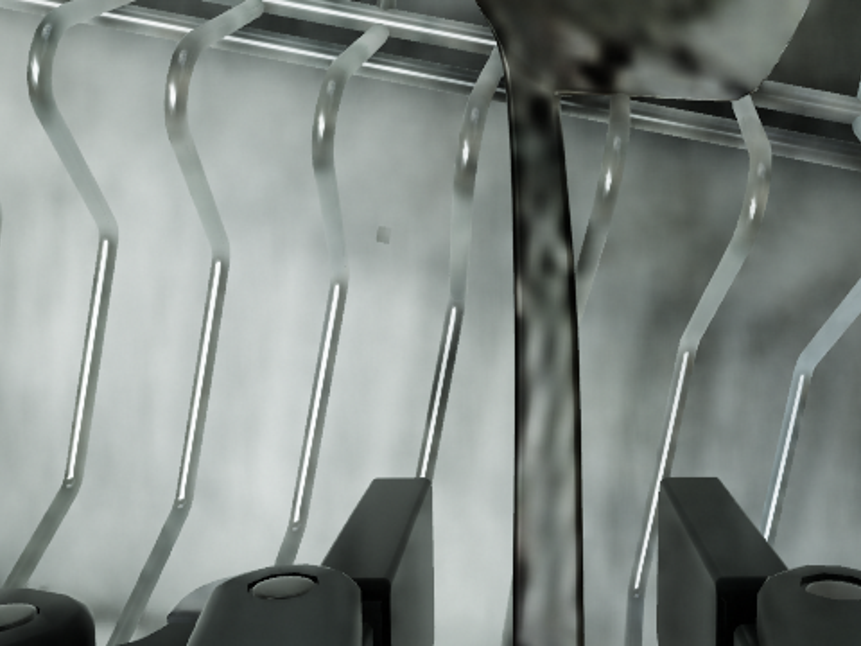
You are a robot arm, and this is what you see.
Q1. Distance between end-effector fingertips and the metal dish rack at <338, 15>?
A1. 0.117 metres

Q2. need to line the fingers up with pixel <52, 157>, which way, left or right?
A2. left

Q3. move needed by the fingertips to reach pixel <472, 305>, gripper frame
A3. left by 0.014 metres; up by 0.023 metres; forward by 0.103 metres

